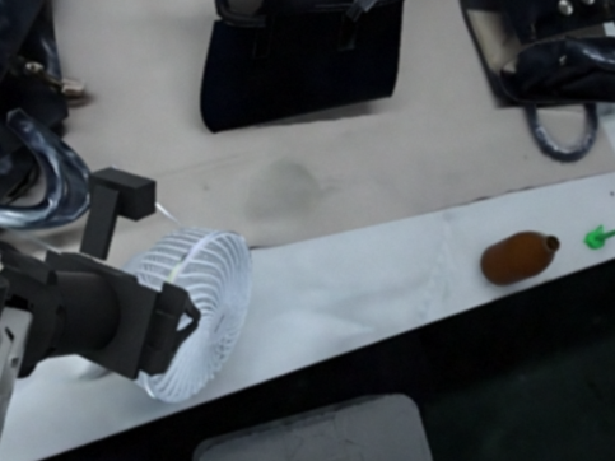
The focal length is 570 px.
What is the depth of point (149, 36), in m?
0.773
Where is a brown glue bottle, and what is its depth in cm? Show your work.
Position in the image: (502, 256)
Opposite edges: (481, 270), (560, 242)
Size in the image = sqrt((560 - 481)**2 + (270 - 242)**2) = 84 px
True size ~ 11.5 cm
Depth = focal length * true size / size in the image = 570 * 11.5 / 84 = 78.0 cm
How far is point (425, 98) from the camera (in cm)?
84.0
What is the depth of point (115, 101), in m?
0.746
